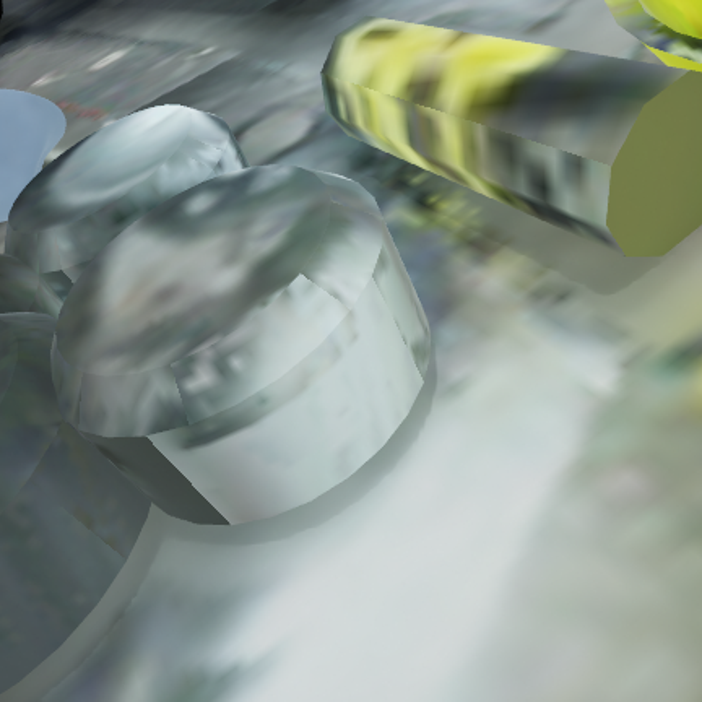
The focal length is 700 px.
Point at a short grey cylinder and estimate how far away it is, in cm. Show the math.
Location: (259, 411)
Edges: (70, 424), (407, 274)
Span in the image = sqrt((407 - 70)**2 + (424 - 274)**2) = 369 px
Real span ~ 4.6 cm
Distance from the camera = focal length * real span / span in the image = 700 * 4.6 / 369 = 8.7 cm
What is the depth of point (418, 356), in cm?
9.6
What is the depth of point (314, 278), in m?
0.082
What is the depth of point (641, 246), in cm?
9.9
